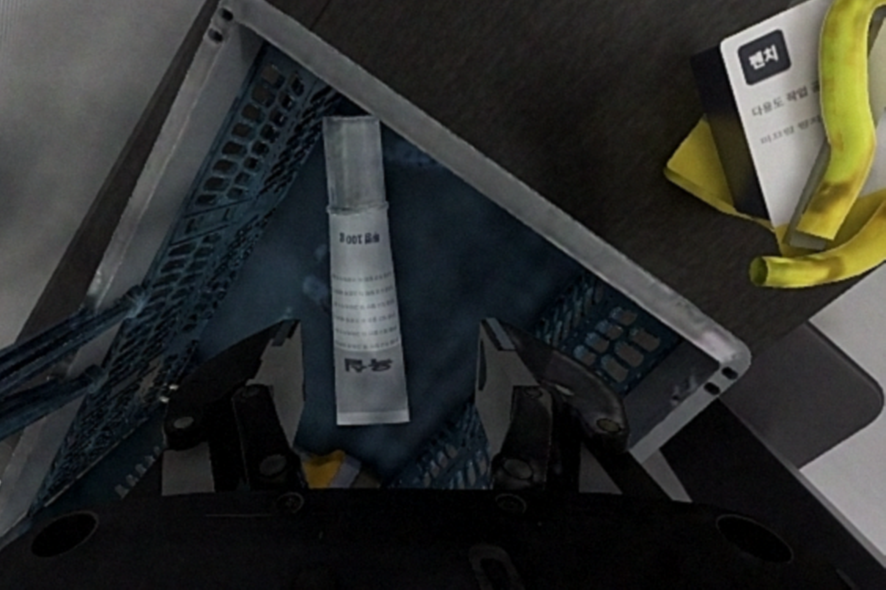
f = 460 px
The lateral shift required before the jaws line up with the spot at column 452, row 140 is 2 cm right.
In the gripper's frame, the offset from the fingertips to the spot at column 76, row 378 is 13 cm left, 3 cm down and 5 cm forward.
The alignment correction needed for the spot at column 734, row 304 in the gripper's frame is 21 cm right and 3 cm down.
